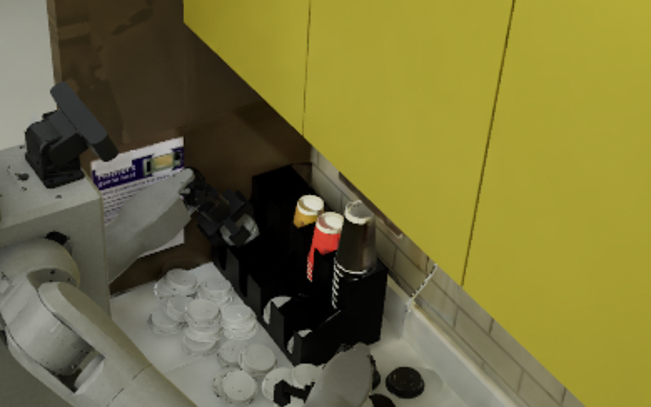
camera to the black lid at pixel 411,379 distance pls
A: 12.4 ft
B: 19.8 ft
C: 31.6 ft
D: 7.8 ft
Answer:
D
camera to the white lid at pixel 236,389 distance pls
A: 16.1 ft
B: 7.6 ft
C: 3.6 ft
D: 34.2 ft
Answer:
B
camera to the point at 361,276 distance pls
A: 7.6 ft
B: 3.8 ft
C: 15.3 ft
Answer:
A
